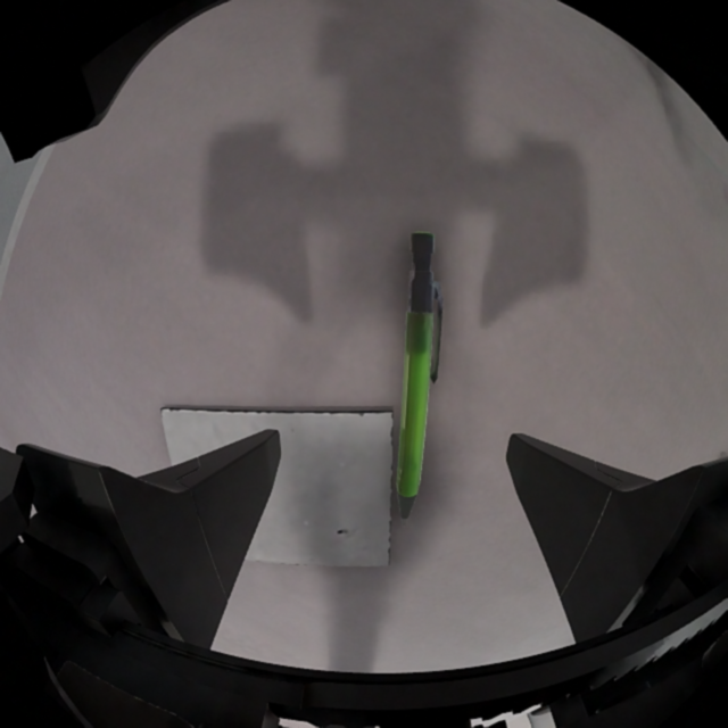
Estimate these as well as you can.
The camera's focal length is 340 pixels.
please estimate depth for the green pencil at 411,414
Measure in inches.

6.0 inches

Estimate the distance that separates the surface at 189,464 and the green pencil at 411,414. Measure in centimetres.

10.5 centimetres

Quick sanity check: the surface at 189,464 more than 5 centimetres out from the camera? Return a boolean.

true

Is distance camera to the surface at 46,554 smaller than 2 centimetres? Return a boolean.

false

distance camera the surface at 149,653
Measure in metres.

0.029 metres

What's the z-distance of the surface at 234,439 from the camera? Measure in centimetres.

16.9 centimetres

